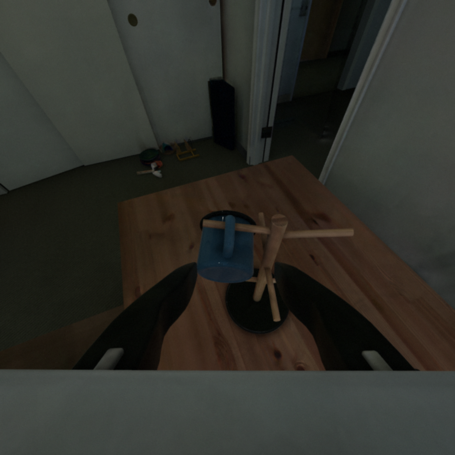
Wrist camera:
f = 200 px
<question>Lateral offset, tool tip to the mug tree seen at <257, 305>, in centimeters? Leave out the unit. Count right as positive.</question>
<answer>7</answer>
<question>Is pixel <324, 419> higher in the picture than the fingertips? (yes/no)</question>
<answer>no</answer>
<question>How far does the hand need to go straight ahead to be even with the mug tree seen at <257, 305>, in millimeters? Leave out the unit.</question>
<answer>273</answer>
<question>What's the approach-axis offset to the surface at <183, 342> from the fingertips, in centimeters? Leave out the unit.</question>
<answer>23</answer>
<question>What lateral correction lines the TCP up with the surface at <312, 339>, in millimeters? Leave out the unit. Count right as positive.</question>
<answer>184</answer>
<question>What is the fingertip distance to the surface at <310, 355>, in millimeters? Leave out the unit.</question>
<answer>395</answer>
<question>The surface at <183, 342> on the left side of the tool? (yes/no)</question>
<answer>yes</answer>
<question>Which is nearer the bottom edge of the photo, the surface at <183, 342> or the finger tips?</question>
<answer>the surface at <183, 342></answer>
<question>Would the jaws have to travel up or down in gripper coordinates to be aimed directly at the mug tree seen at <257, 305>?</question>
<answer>down</answer>
